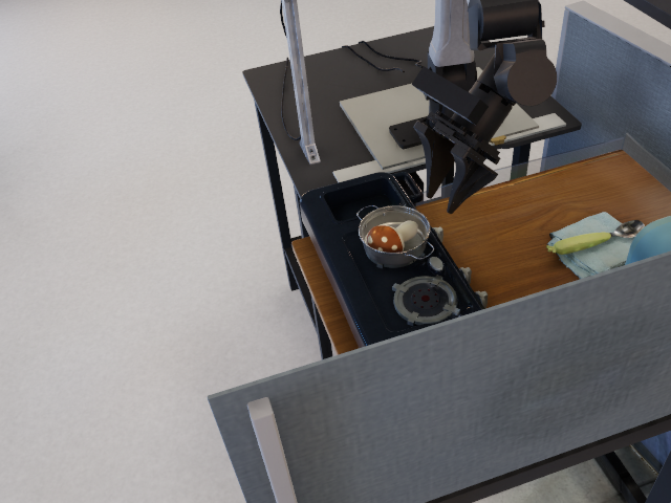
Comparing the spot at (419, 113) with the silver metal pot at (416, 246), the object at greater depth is the spot at (419, 113).
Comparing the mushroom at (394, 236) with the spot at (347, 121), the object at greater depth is the spot at (347, 121).
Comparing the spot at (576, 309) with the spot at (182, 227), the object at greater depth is the spot at (182, 227).
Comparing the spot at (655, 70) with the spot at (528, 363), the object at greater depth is the spot at (655, 70).
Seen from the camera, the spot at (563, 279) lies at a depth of 0.942 meters.
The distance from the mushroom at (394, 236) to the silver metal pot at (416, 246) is 0.032 meters.
